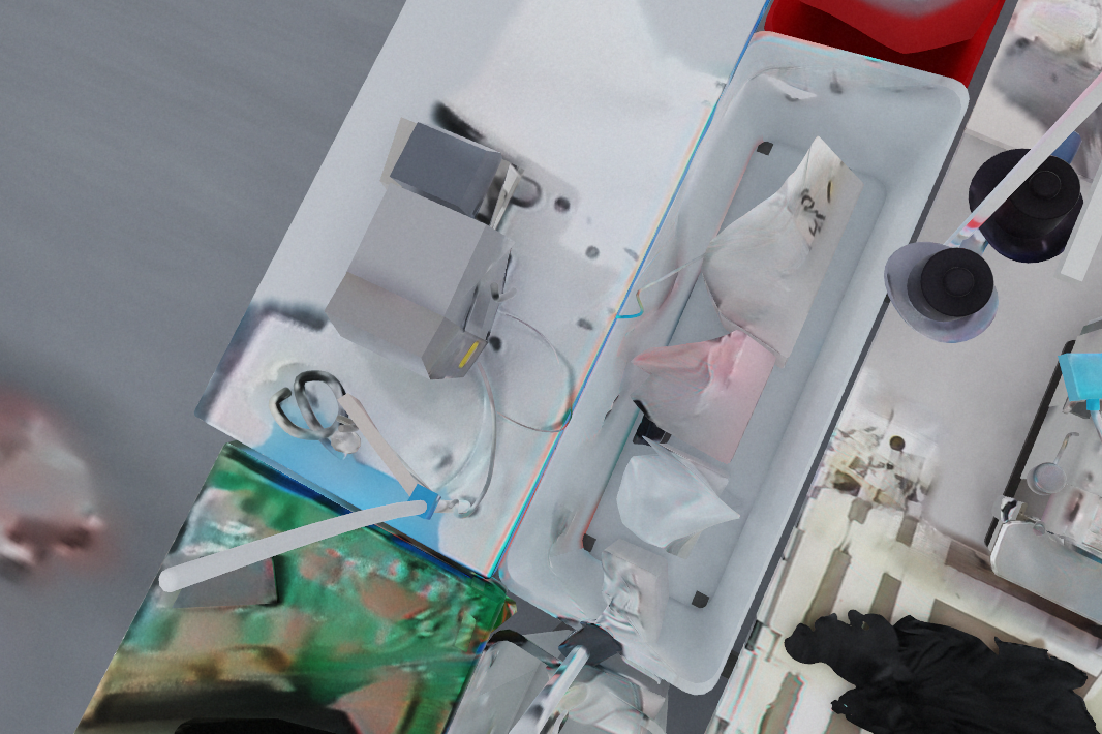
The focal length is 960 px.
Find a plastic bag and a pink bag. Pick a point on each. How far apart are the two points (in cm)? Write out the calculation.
Plastic bag: pixel (680, 482), depth ≈ 147.0 cm
Pink bag: pixel (726, 388), depth ≈ 154.0 cm
Gap across the image ≈ 15.7 cm
Depth gap = 154.0 - 147.0 = 7.0 cm
Distance = sqrt(gap across the image^2 + depth gap^2) = sqrt(15.7^2 + 7.0^2) = 17.2 cm
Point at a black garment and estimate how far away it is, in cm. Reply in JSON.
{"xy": [992, 727], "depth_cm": 123.9}
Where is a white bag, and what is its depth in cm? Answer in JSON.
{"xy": [769, 253], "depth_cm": 147.8}
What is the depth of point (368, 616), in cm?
142.2
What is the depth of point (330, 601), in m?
1.44
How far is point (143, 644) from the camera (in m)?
1.48
